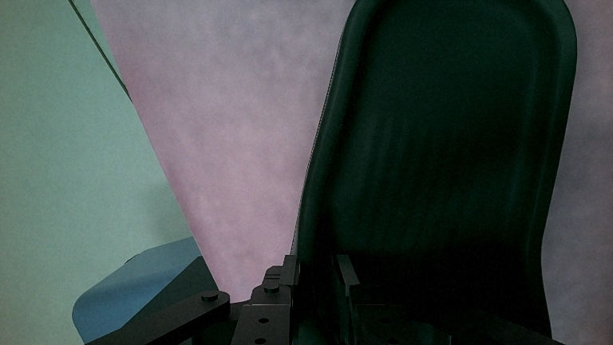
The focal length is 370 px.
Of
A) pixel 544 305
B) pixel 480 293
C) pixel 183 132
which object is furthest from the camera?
pixel 183 132

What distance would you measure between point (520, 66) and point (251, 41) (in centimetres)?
12.2

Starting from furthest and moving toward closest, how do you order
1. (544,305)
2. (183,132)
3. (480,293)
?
(183,132) > (480,293) > (544,305)

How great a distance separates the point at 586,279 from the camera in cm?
18.1

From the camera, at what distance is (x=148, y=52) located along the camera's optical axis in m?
0.203

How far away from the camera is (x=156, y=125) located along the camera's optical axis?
0.699ft

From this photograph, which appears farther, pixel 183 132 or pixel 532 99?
pixel 183 132

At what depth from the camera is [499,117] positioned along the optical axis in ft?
0.485

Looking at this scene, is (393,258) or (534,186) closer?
(534,186)

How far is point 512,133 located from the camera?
5.83 inches

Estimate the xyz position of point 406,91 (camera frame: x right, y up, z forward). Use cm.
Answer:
(4.1, 3.3, 15.1)

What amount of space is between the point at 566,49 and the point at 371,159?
78mm

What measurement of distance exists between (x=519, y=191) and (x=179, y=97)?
6.78 inches

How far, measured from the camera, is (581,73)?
0.524 ft

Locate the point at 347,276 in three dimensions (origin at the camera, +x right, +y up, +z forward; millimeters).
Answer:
(15, -37, 132)

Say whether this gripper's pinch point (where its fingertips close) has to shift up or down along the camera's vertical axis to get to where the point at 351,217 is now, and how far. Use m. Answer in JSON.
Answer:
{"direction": "up", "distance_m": 0.026}

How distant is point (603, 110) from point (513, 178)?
0.055m

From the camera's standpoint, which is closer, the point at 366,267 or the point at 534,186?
the point at 534,186

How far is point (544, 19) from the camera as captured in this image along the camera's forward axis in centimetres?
13.1

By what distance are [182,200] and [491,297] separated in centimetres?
17.0

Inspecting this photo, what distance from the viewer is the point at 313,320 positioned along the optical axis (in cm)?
13.3

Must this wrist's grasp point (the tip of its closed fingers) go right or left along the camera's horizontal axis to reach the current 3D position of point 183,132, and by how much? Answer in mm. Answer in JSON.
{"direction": "left", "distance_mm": 74}

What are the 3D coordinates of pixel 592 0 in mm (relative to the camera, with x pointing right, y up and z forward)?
(117, 70, 152)

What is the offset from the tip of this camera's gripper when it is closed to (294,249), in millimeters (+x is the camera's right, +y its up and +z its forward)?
(-10, 13, 6)

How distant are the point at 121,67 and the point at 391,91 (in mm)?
152

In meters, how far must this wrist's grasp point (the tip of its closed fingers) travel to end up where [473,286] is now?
0.069

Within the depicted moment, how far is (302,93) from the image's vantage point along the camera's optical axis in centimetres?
18.9
